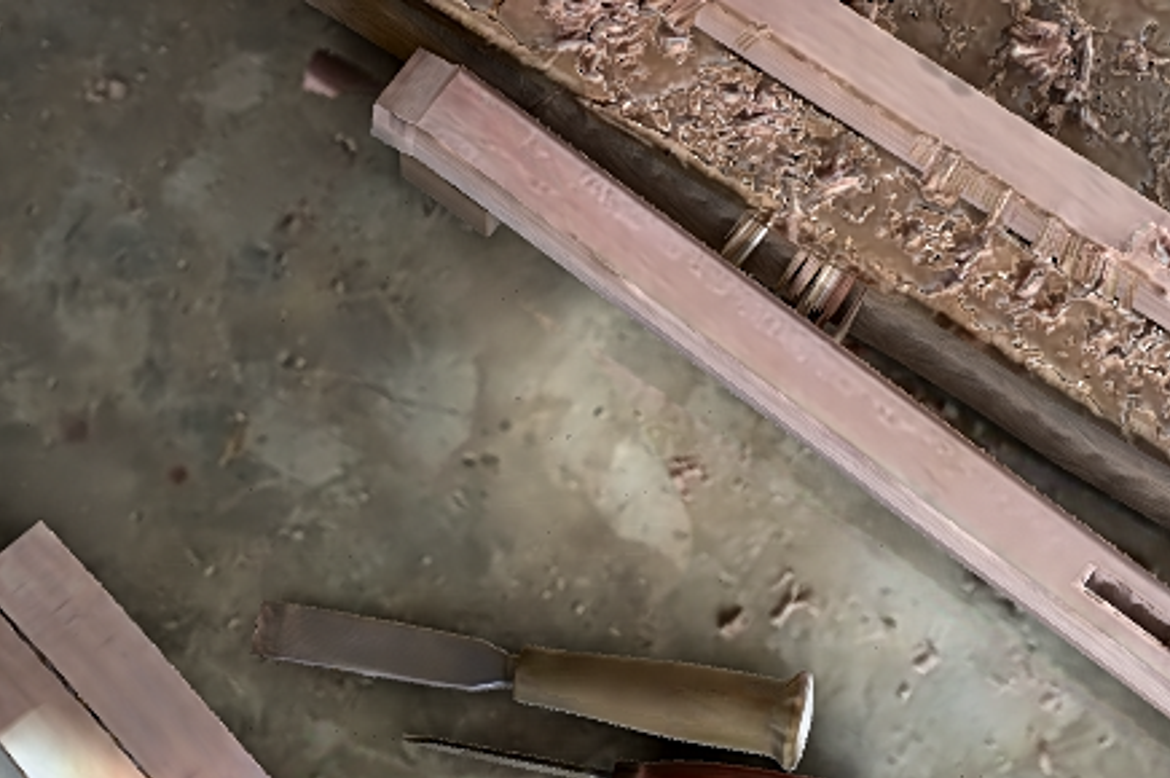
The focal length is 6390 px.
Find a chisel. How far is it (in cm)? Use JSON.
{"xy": [583, 690], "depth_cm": 257.7}
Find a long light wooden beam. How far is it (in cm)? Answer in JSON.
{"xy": [1055, 586], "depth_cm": 253.9}
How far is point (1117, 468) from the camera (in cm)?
257.0
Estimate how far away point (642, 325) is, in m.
2.603
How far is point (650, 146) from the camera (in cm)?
256.7
